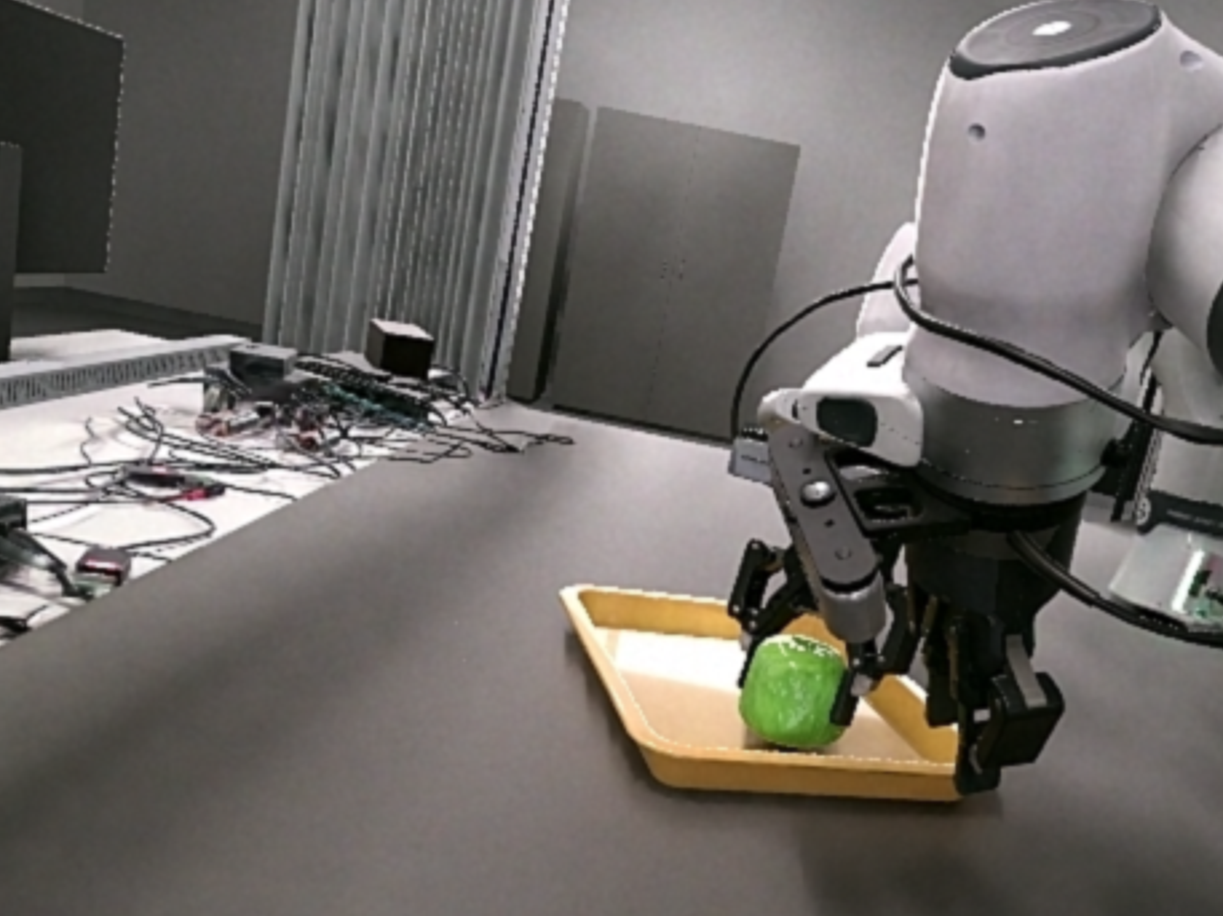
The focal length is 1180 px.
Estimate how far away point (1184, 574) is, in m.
1.40
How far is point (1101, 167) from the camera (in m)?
0.40
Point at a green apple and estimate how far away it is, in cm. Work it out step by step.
Pixel: (777, 703)
Edges: (792, 634), (792, 746)
Apparent span = 746 − 634 = 112 px
True span ≈ 7.7 cm
Depth = focal length × true span / apparent span = 1180 × 7.7 / 112 = 81.1 cm
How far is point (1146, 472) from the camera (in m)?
2.11
